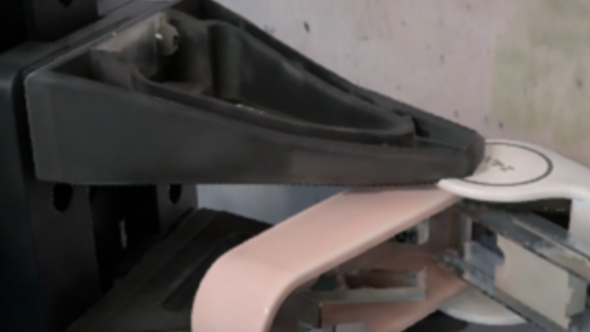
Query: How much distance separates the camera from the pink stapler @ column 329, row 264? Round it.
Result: Approx. 0.18 meters.
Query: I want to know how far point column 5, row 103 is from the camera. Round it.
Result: Approx. 0.19 meters.
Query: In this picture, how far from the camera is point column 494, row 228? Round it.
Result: Approx. 0.19 meters.
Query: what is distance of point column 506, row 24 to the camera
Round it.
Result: Approx. 0.22 meters.
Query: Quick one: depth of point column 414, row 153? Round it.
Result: Approx. 0.20 meters.
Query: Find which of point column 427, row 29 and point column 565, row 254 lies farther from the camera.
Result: Point column 427, row 29.
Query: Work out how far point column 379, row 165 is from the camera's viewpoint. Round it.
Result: Approx. 0.20 meters.
